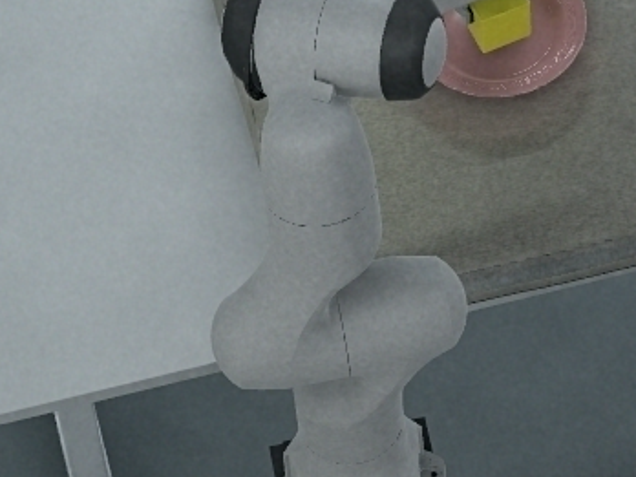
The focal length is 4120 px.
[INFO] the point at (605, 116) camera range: 4.50 m
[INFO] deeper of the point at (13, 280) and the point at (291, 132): the point at (13, 280)
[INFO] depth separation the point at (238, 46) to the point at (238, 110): 0.67 m
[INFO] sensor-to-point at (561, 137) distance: 4.49 m
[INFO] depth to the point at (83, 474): 5.07 m
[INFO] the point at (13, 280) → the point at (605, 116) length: 0.67 m
